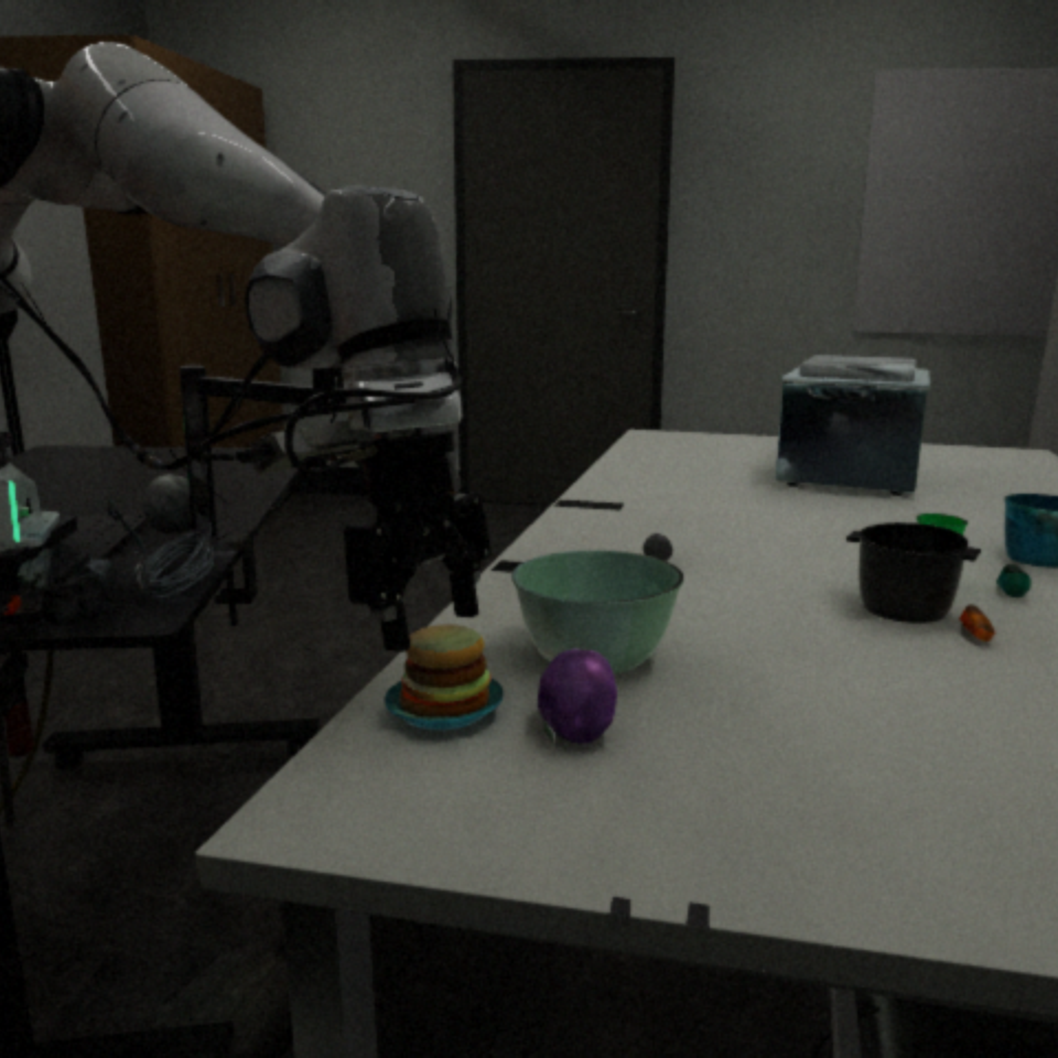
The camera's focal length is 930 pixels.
[request] Taking depth into account, what's the distance between the green bowl seen at (600, 609) and the blue pot seen at (1045, 516)?
[1] 0.703 m [2] 0.321 m
[reply] 1
[request] Calculate the distance from the boxy appliance seen at (867, 435) to the black pot seen at (893, 558).
[1] 0.329 m [2] 0.163 m [3] 0.664 m [4] 0.081 m
[reply] 3
[request] Checking: how far is the green bowl seen at (600, 609) from my camera right now?
[1] 0.411 m [2] 0.809 m
[reply] 2
[request] Which sits further from the lens, the blue pot seen at (1045, 516) or the shiny purple ovoid seen at (587, 693)?
[1] the blue pot [2] the shiny purple ovoid
[reply] 1
[request] Do you know how wide the shiny purple ovoid seen at (587, 693) is?
[1] 0.062 m [2] 0.129 m [3] 0.266 m
[reply] 1
[request] Let's figure out how wide the boxy appliance seen at (867, 435) is.
[1] 0.239 m [2] 0.157 m [3] 0.104 m
[reply] 1
